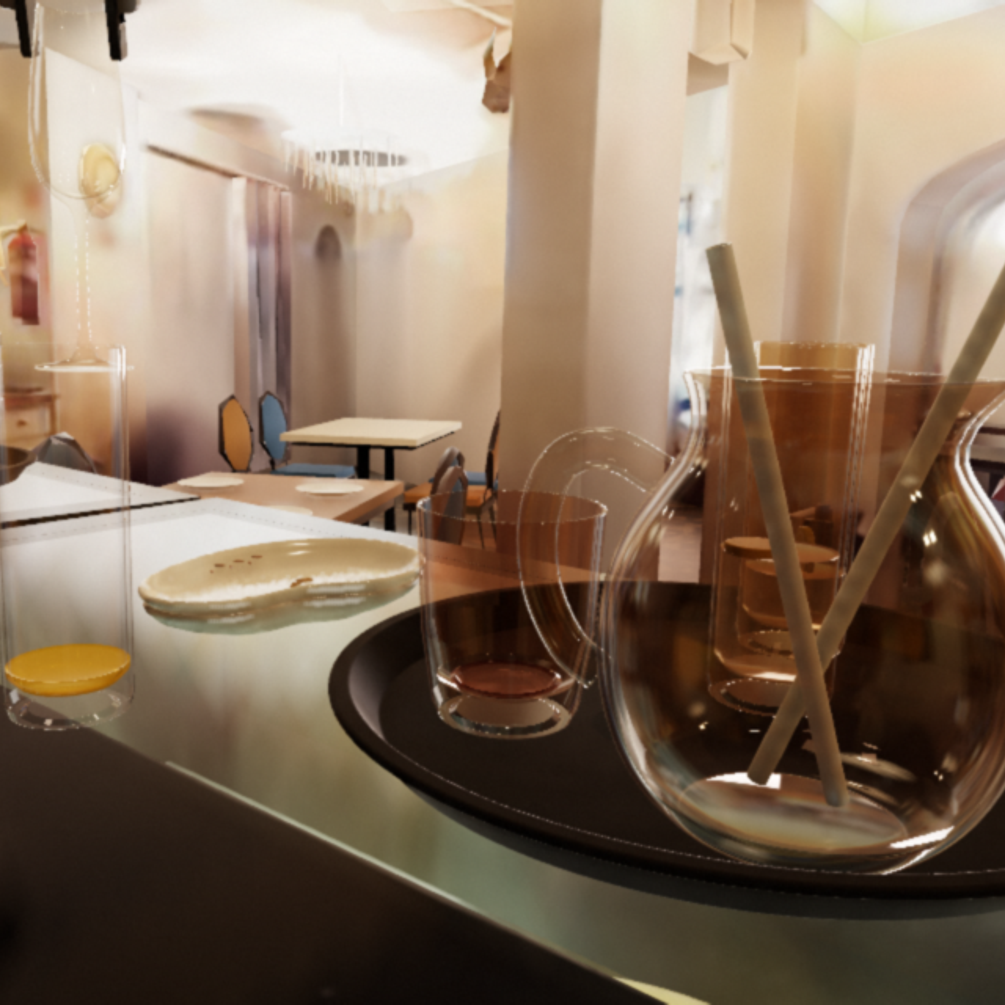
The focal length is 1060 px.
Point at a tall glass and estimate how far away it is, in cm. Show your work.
Position in the image: (63, 683)
Edge pixels: (53, 342), (63, 729)
Size in the image = √((63 − 53)² + (729 − 342)²) = 387 px
Actual size ≈ 16.7 cm
Depth = focal length × actual size ÷ size in the image = 1060 × 16.7 ÷ 387 = 45.7 cm
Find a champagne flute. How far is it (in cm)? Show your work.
Position in the image: (76, 116)
Edge pixels: (36, 171), (124, 171)
Size in the image = 124 − 36 = 88 px
Actual size ≈ 5.4 cm
Depth = focal length × actual size ÷ size in the image = 1060 × 5.4 ÷ 88 = 65.0 cm
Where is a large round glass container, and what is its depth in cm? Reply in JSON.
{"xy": [864, 661], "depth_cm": 30.0}
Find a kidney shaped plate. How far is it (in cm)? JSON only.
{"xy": [274, 567], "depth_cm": 69.5}
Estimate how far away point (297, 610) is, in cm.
60.2
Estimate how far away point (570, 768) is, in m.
0.422
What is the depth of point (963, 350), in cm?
33.4
